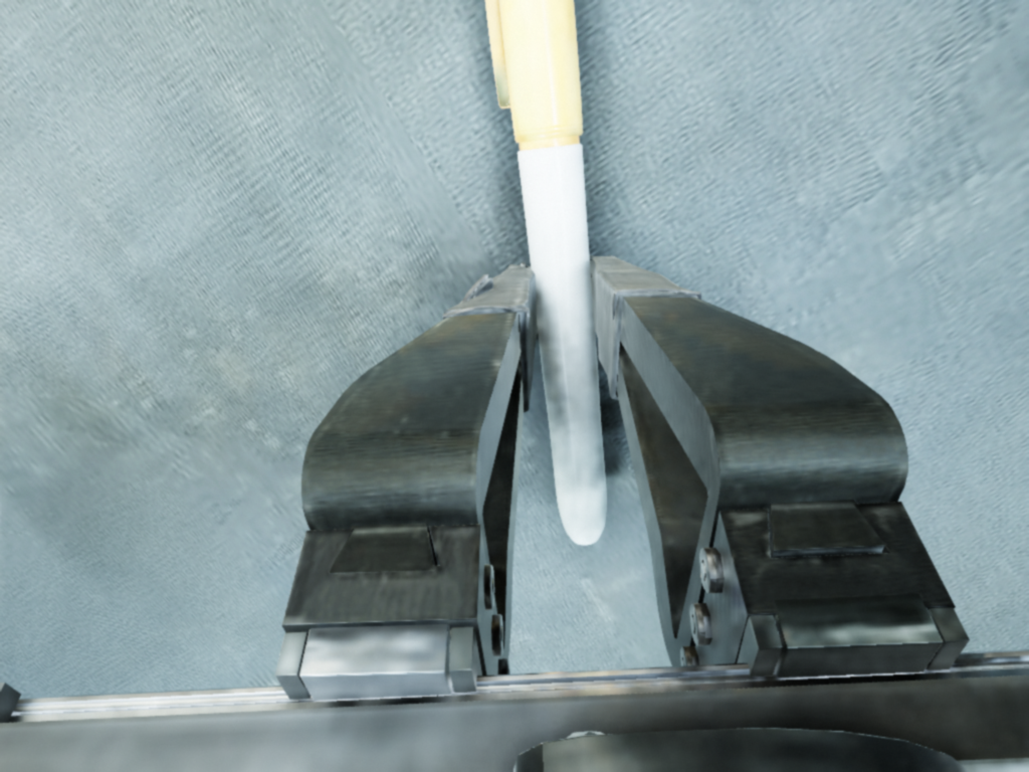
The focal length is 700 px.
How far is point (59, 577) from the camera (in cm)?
18.6
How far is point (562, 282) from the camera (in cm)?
13.6
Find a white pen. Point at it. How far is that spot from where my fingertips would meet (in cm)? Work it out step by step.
Where the fingertips would meet: at (559, 266), depth ~ 14.7 cm
White pen: at (576, 447), depth ~ 14.8 cm
Forward = object depth - fingertip depth = 14.8 - 14.7 = 0.1 cm
Right of the fingertips ~ 0.4 cm
Down from the fingertips ~ 3.8 cm
Total distance = sqrt(forward**2 + right**2 + down**2) = sqrt(0.1**2 + 0.4**2 + 3.8**2) = 3.8 cm
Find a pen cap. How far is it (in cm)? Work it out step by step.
Pixel: (543, 74)
Opposite edges: (494, 72), (578, 65)
Apparent size = sqrt((578 - 494)**2 + (72 - 65)**2) = 84 px
Physical size ~ 1.6 cm
Distance from the camera = focal length * physical size / apparent size = 700 * 1.6 / 84 = 13.3 cm
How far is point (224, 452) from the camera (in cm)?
17.3
